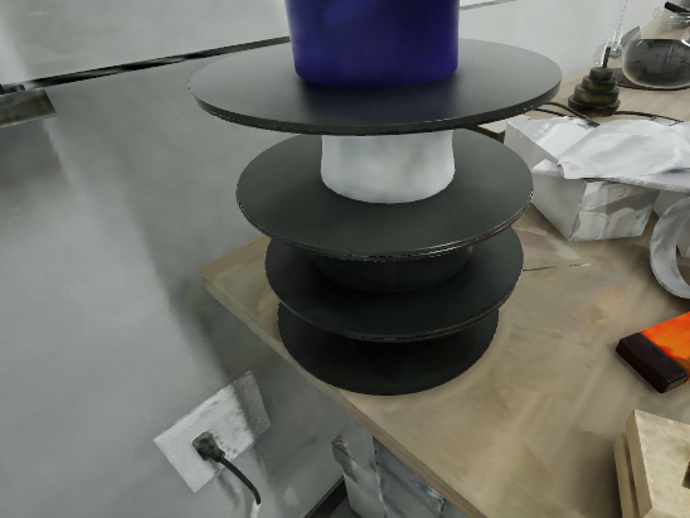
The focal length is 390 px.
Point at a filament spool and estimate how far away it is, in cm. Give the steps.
Pixel: (442, 293)
Edges: (264, 264), (522, 266)
Apparent size = √((522 - 264)² + (266 - 264)²) = 258 px
True size ≈ 19.2 cm
Distance from the camera = focal length × true size / apparent size = 390 × 19.2 / 258 = 29.0 cm
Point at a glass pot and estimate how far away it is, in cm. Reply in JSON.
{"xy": [669, 39], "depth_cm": 82.6}
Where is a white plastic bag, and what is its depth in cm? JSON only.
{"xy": [642, 149], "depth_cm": 41.7}
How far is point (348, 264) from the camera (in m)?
0.260
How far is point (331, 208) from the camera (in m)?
0.235
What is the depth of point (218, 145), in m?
0.389
